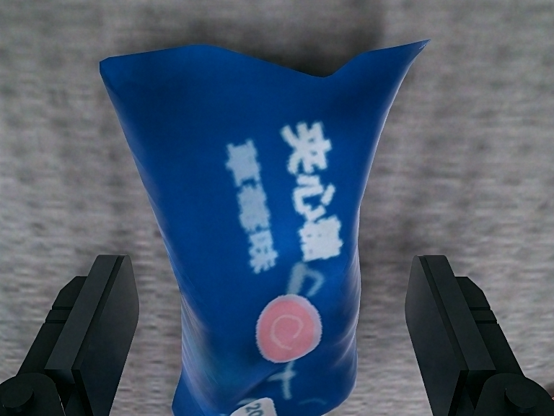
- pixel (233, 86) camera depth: 0.090m
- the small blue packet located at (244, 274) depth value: 0.105m
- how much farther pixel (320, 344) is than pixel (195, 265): 0.028m
